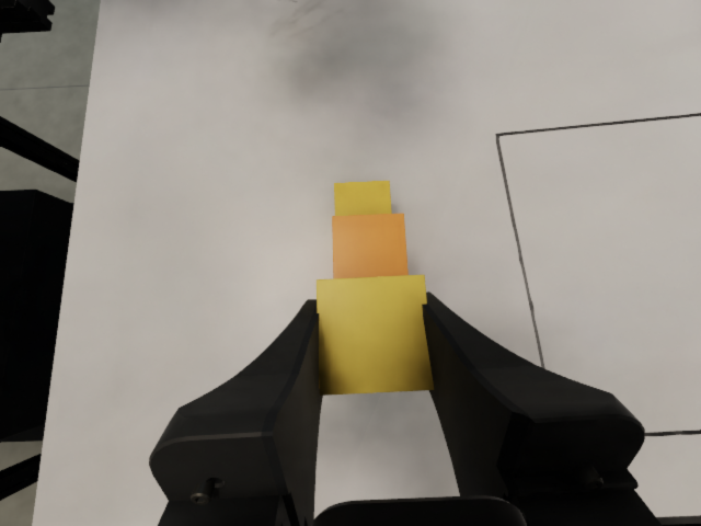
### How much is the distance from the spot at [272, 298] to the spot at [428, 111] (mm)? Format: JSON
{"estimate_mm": 214}

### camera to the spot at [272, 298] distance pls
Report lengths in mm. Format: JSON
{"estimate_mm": 234}

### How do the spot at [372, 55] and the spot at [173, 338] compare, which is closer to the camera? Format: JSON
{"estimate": "spot at [173, 338]"}

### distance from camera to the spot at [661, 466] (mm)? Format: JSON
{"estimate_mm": 206}

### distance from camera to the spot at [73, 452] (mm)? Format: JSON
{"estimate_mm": 216}

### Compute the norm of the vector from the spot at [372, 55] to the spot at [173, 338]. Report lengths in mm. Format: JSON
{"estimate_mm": 305}

